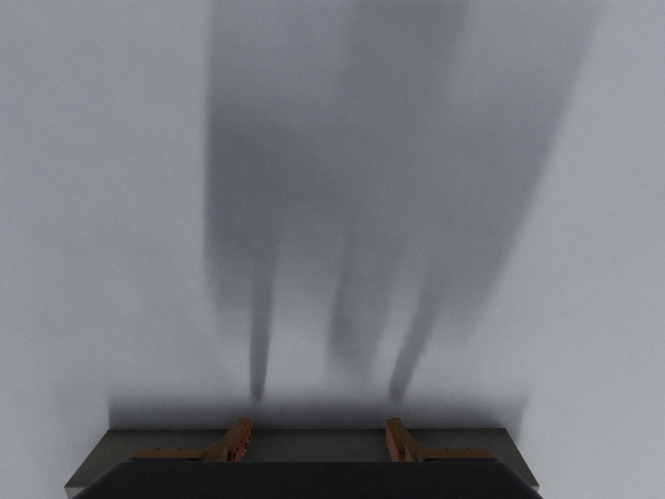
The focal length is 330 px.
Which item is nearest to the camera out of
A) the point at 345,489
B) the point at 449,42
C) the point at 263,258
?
the point at 345,489

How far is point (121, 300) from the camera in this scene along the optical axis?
0.177 metres

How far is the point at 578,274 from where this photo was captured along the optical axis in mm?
170

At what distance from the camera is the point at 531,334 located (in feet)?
0.596

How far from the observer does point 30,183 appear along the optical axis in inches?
6.21

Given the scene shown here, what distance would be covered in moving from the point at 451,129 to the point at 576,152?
5.8 centimetres

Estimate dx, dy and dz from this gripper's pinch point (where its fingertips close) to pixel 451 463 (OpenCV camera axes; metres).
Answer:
(0.046, -0.029, -0.073)

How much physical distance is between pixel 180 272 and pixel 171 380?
6.9cm

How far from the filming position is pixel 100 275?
172mm

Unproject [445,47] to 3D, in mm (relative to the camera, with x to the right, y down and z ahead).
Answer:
(47, -84, 139)

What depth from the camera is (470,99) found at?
0.145m

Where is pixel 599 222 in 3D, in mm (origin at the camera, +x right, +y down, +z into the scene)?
(129, -13, 162)

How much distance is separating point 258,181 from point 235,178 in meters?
0.011

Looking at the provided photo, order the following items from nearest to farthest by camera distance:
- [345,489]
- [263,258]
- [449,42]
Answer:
[345,489]
[449,42]
[263,258]

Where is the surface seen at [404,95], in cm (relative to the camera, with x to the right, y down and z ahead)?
(3.1, -6.7, 14.5)

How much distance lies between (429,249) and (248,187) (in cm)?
9.3

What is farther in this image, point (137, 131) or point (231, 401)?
point (231, 401)

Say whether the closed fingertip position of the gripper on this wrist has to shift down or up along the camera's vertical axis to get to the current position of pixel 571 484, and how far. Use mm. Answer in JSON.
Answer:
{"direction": "down", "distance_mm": 54}

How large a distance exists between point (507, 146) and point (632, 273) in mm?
96

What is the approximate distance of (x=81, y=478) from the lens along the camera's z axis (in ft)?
0.571

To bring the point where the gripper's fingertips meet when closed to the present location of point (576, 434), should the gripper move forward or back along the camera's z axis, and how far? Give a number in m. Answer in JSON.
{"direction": "forward", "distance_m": 0.022}

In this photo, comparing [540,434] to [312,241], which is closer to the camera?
[312,241]

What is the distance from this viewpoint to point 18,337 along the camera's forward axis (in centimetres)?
18.4

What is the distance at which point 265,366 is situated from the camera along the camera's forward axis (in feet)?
0.621

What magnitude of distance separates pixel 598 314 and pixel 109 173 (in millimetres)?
256

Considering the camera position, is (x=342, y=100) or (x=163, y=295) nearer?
(x=342, y=100)

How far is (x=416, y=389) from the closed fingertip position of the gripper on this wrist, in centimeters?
6.0
